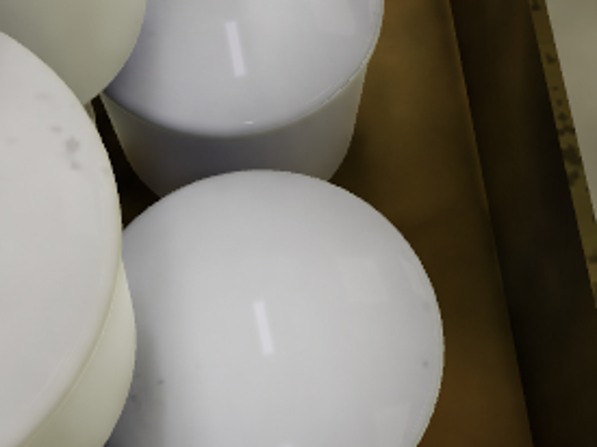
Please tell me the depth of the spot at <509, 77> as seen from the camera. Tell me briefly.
Roughly 29.2cm from the viewpoint.
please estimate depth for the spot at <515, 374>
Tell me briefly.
Looks like 31.2cm.
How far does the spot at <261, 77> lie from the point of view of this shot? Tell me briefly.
Close to 25.3cm.
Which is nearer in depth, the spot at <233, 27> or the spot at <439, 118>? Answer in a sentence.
That's the spot at <233, 27>.
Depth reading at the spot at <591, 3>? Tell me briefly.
About 36.8cm.
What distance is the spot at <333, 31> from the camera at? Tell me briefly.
About 25.8cm.
